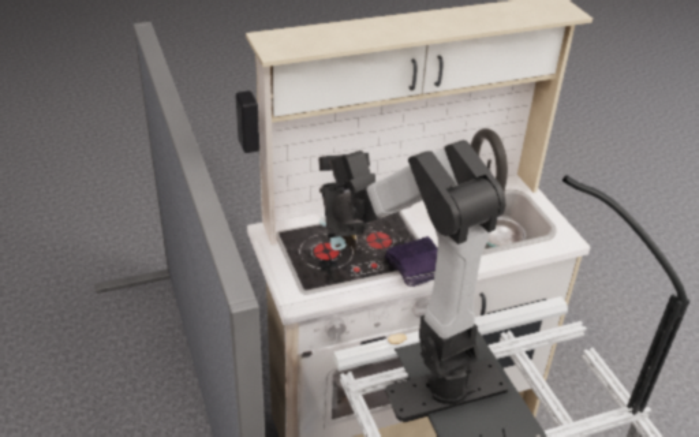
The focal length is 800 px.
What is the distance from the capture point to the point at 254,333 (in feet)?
4.120

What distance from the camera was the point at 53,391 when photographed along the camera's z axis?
211.6cm

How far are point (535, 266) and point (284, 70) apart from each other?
658mm

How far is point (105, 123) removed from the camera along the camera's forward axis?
123.57 inches

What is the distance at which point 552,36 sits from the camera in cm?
156.5

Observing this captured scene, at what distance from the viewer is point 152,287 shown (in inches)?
95.86

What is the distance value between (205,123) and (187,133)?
1.608 m

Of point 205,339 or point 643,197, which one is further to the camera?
point 643,197

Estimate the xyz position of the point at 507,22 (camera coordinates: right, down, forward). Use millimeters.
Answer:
(292, -362, 1484)

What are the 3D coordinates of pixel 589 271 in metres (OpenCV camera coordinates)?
(0.766, 0.168, 2.566)

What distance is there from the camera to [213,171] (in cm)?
291.6

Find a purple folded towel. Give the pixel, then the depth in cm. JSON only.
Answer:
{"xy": [407, 262], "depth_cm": 156.6}

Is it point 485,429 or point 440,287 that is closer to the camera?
point 440,287

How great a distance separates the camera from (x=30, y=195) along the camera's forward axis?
9.067ft

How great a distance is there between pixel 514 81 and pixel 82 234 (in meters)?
1.604

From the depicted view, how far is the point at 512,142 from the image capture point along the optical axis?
1.790 meters

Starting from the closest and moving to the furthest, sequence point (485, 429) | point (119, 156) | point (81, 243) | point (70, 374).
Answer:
point (485, 429), point (70, 374), point (81, 243), point (119, 156)

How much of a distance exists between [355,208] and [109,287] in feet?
4.294
